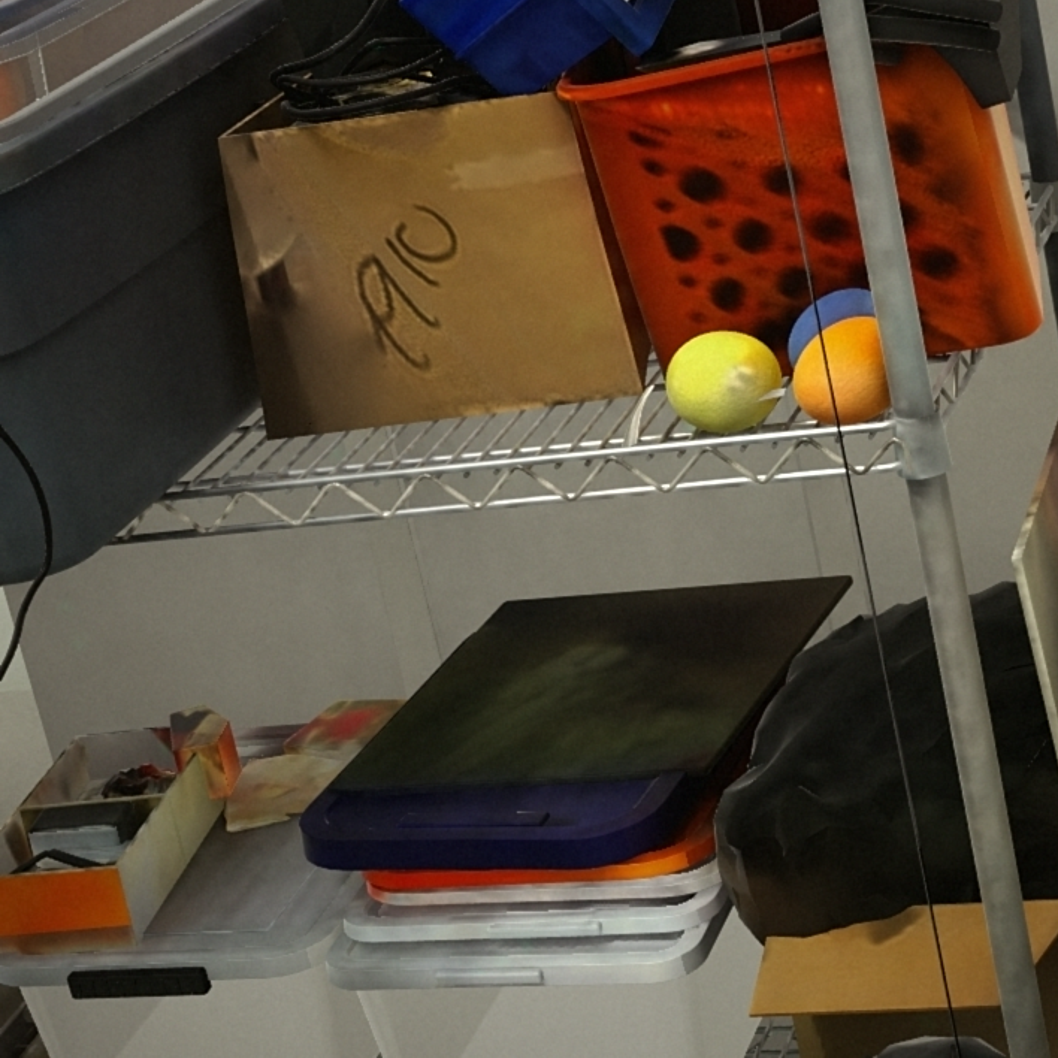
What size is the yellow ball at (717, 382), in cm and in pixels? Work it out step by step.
Physical size: about 7.2 cm
Edge pixels: (669, 399), (778, 363)
Size in pixels = sqrt((778 - 669)^2 + (399 - 363)^2) = 115 px
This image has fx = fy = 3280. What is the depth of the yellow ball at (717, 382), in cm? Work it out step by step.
Depth = focal length * physical size / size in pixels = 3280 * 7.2 / 115 = 205.4 cm
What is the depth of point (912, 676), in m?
2.35
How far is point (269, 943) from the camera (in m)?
2.36
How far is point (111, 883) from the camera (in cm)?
238.0
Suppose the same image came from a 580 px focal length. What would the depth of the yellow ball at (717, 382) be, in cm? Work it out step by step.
Depth = focal length * physical size / size in pixels = 580 * 7.2 / 115 = 36.3 cm
